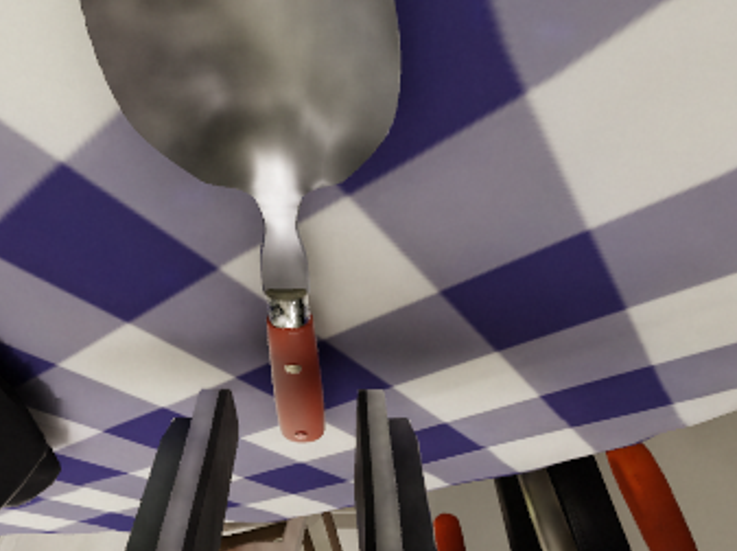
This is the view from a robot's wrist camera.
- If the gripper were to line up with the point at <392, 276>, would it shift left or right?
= right
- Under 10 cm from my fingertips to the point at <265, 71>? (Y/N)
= Y
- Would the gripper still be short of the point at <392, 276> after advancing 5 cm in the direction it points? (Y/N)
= N
